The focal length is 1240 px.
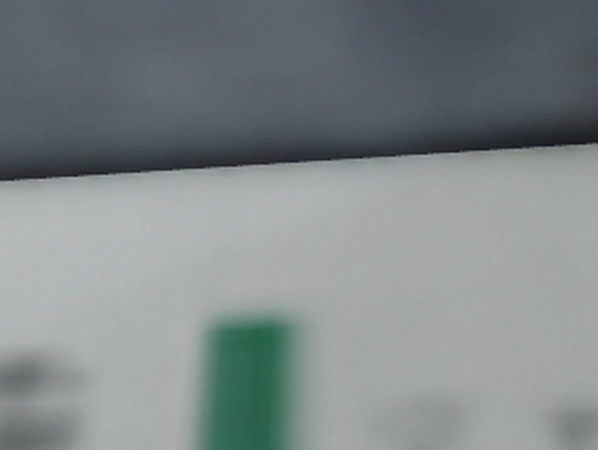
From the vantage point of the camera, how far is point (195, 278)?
0.08m

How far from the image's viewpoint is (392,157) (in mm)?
82

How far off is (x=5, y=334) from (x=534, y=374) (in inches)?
1.23

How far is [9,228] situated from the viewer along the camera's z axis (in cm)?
8.1

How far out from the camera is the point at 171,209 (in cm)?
8.1

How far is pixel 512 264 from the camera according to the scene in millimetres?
74

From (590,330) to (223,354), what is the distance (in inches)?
0.82

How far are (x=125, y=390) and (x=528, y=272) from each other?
0.97 inches

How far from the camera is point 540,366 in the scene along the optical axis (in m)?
0.07

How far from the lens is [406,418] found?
0.07 meters

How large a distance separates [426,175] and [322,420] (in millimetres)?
21

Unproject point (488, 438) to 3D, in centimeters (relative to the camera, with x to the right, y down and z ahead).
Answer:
(1.0, 1.1, 6.5)

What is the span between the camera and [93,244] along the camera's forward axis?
79 mm

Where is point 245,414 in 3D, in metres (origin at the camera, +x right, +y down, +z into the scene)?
(-0.003, 0.010, 0.068)

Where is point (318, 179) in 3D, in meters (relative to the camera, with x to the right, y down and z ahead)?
(0.001, -0.003, 0.081)

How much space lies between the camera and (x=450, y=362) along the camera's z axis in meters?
0.07

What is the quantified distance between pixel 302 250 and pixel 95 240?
1.4cm
